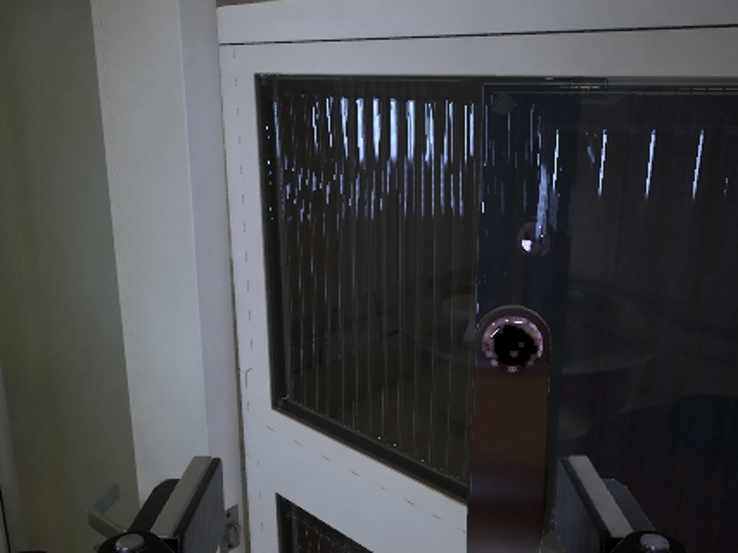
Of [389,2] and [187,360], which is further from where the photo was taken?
[187,360]

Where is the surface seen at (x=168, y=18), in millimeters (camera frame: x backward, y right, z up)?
(-688, -191, 247)

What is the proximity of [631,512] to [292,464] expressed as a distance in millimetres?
316

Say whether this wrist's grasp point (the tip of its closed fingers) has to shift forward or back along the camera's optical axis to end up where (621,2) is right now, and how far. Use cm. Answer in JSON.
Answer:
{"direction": "forward", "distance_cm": 5.0}

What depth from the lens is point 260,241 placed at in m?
0.425

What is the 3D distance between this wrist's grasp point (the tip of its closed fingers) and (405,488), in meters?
0.193

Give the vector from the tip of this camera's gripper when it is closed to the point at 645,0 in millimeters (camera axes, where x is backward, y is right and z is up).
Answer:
(-44, 88, 146)

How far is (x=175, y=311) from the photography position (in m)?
0.789

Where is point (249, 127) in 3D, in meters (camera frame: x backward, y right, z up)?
(-0.409, -0.068, 0.085)

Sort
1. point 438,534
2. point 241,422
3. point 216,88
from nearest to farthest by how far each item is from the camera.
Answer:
point 438,534, point 216,88, point 241,422

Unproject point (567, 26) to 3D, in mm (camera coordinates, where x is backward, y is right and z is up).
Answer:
(-263, 73, 92)

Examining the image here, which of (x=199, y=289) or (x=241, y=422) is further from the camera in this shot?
(x=241, y=422)

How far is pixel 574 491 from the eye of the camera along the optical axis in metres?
0.165

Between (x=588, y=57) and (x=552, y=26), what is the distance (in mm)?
19

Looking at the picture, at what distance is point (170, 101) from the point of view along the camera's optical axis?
714 mm

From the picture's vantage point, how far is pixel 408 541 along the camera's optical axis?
38.7 centimetres

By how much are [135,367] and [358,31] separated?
2.137 feet

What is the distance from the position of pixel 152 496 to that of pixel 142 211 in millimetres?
667

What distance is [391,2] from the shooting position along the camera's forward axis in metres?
0.318

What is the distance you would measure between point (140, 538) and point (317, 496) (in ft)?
1.021

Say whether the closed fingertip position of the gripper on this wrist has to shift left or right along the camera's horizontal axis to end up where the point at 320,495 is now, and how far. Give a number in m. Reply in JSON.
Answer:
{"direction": "left", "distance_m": 0.035}

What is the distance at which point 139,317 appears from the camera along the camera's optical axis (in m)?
0.848

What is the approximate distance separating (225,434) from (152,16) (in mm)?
451

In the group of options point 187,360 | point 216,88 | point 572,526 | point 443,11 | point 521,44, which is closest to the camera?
point 572,526

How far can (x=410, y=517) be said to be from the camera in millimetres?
382

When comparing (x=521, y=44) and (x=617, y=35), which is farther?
(x=521, y=44)

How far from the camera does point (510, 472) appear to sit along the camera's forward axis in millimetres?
177
